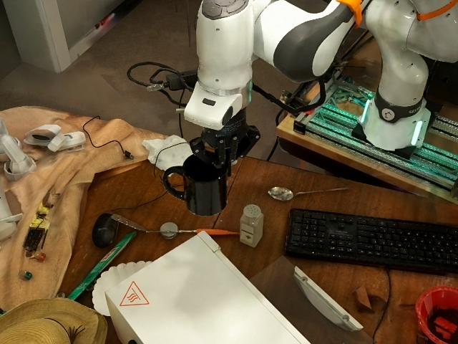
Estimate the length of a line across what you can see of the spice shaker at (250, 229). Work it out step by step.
Actual size ~ 5.4 cm
Edge pixels: (239, 229), (262, 229)
Size in the image = 262 - 239 = 23 px
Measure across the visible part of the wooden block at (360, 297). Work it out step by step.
Actual size ~ 5.1 cm
Edge pixels: (357, 287), (364, 309)
Size in the image = sqrt((364 - 357)**2 + (309 - 287)**2) = 23 px
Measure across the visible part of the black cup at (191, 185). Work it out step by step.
Actual size ~ 12.3 cm
Edge pixels: (164, 185), (227, 185)
Size in the image = 227 - 164 = 63 px
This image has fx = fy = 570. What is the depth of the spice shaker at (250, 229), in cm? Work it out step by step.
Distance from the camera = focal length * actual size / size in the image = 570 * 5.4 / 23 = 133.8 cm
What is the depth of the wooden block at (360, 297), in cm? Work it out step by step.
Distance from the camera = focal length * actual size / size in the image = 570 * 5.1 / 23 = 126.4 cm
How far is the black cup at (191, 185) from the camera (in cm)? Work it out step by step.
Distance from the camera = focal length * actual size / size in the image = 570 * 12.3 / 63 = 111.3 cm
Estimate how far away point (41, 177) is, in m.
1.490
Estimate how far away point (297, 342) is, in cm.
95.5
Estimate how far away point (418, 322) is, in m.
1.154
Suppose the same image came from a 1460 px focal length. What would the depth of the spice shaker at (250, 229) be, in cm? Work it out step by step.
Distance from the camera = focal length * actual size / size in the image = 1460 * 5.4 / 23 = 342.8 cm
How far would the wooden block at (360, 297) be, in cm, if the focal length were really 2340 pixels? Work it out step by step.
Distance from the camera = focal length * actual size / size in the image = 2340 * 5.1 / 23 = 518.9 cm
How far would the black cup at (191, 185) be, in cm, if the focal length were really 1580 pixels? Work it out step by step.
Distance from the camera = focal length * actual size / size in the image = 1580 * 12.3 / 63 = 308.5 cm
